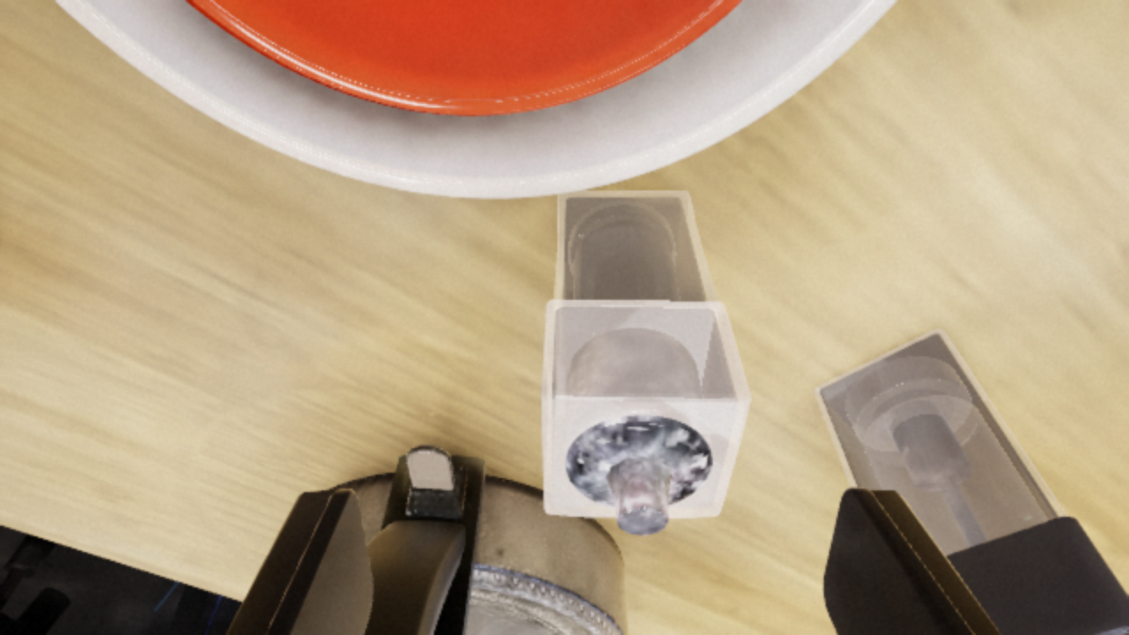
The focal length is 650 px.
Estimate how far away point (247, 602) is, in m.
0.07
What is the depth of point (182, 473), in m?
0.26
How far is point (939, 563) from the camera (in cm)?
7.6
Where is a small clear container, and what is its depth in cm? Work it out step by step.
Position in the image: (674, 411)
Endpoints: (543, 363), (742, 363)
Apparent span = 742 − 543 = 199 px
True span ≈ 3.7 cm
Distance = focal length × true span ÷ apparent span = 650 × 3.7 ÷ 199 = 12.1 cm
